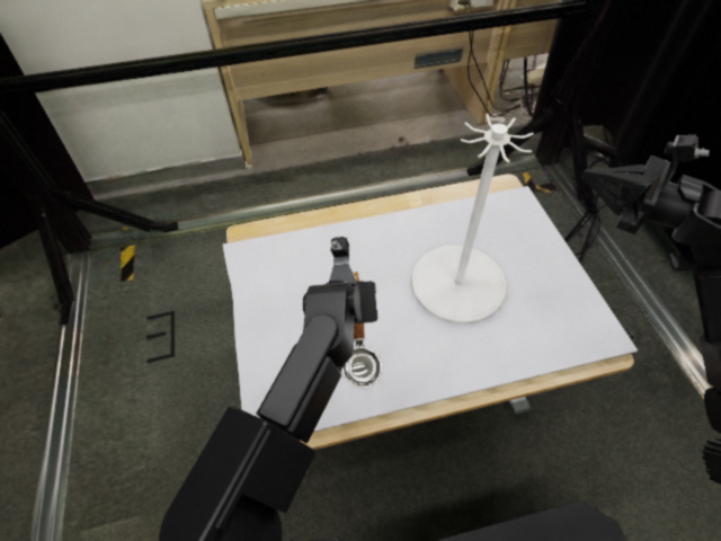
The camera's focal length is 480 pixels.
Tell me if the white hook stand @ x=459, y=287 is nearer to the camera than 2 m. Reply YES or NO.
YES.

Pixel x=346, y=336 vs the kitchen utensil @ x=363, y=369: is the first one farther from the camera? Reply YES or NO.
NO.

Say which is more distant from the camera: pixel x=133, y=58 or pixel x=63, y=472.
My answer is pixel x=133, y=58.

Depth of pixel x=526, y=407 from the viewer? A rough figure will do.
About 1.5 m from the camera.

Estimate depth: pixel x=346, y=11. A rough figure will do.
That's 1.8 m.

